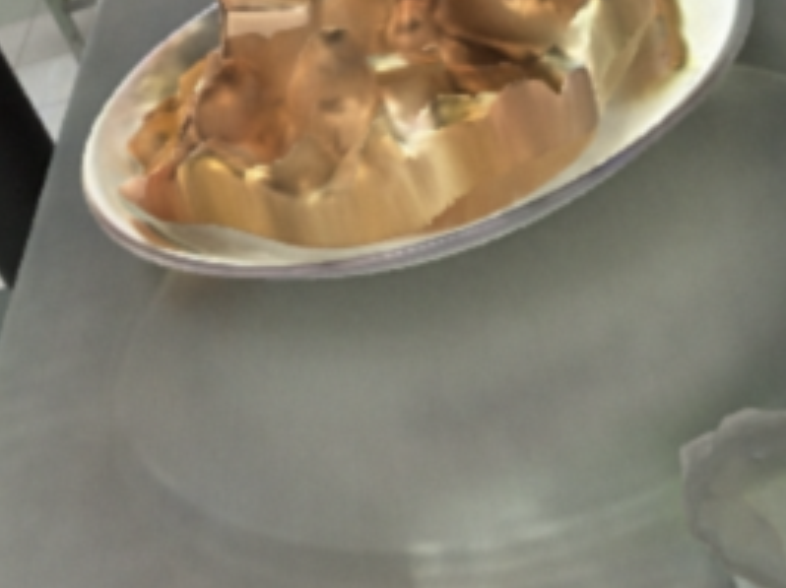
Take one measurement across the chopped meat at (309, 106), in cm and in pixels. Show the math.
Actual size: about 20.3 cm
Opposite edges: (133, 135), (635, 53)
Size in the image = sqrt((635 - 133)^2 + (135 - 53)^2) = 509 px
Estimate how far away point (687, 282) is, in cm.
40.4
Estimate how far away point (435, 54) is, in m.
0.434
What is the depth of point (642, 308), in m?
0.399
